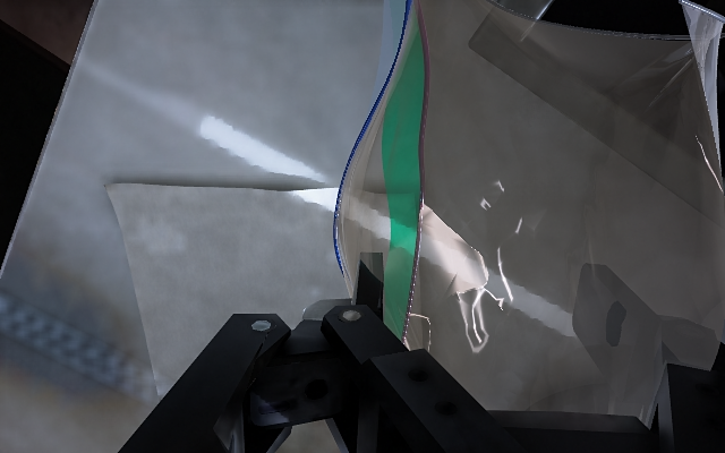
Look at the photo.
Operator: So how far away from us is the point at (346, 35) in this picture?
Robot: 24.9 cm
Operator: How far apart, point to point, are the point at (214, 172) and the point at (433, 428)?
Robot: 23.3 cm
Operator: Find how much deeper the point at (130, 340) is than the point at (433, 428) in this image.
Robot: 27.2 cm
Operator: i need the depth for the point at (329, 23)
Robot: 24.8 cm
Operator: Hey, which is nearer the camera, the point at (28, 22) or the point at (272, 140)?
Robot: The point at (272, 140)
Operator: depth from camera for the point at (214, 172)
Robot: 29.1 cm
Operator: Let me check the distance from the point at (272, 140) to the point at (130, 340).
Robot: 17.0 cm
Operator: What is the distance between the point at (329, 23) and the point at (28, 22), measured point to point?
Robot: 122.6 cm
